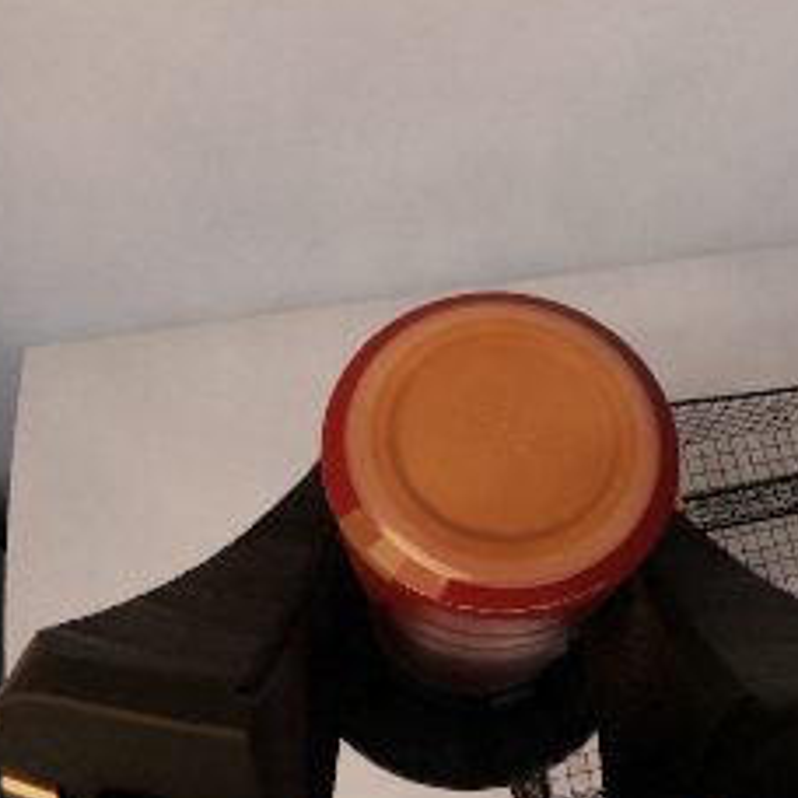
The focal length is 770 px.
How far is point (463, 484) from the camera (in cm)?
6.1
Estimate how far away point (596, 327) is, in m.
0.072
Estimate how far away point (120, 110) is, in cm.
42.1
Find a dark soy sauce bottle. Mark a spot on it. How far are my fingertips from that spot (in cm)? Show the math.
Where the fingertips would meet: pixel (474, 489), depth ≈ 12.0 cm
Dark soy sauce bottle: pixel (474, 488), depth ≈ 6.1 cm
Ahead = object depth − fingertip depth = 6.1 − 12.0 = -5.9 cm
Right of the fingertips ≈ 0.3 cm
Down from the fingertips ≈ -1.6 cm
Distance = √(ahead² + right² + down²) = √((-5.9)² + 0.3² + (-1.6)²) = 6.1 cm
